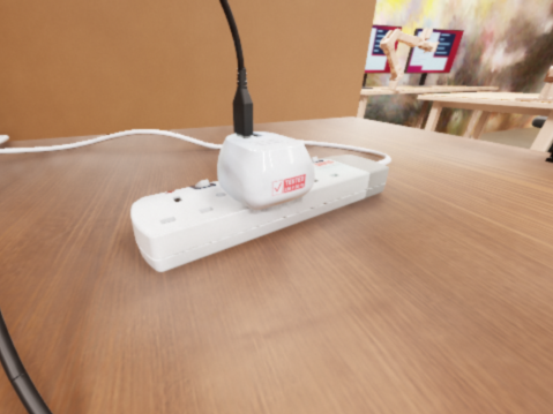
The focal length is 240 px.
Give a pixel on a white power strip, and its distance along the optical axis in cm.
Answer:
(162, 227), 11.6 cm

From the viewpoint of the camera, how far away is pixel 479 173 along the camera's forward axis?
0.288 meters

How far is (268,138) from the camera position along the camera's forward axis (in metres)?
0.146

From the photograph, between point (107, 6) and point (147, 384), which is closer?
point (147, 384)

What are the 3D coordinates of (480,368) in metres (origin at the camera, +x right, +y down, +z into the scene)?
(0.074, 0.059, 0.096)

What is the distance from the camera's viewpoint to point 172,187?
0.223 m

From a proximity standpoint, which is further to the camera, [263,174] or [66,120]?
[66,120]

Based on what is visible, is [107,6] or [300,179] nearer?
[300,179]

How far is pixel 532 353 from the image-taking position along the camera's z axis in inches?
4.05

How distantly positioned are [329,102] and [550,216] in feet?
1.657

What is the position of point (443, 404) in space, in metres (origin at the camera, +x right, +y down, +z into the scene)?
(0.054, 0.065, 0.084)

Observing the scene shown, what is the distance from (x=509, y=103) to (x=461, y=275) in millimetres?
1538

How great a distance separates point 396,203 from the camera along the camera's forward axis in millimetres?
213

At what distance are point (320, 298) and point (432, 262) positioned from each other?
0.247 ft

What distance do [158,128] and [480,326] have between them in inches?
20.92

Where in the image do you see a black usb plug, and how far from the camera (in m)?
[239, 105], 0.139 m

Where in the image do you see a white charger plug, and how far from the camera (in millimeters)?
(254, 175), 122 millimeters

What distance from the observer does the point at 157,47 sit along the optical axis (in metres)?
0.406

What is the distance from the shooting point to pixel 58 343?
0.283ft

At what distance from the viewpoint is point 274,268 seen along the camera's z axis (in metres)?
0.134
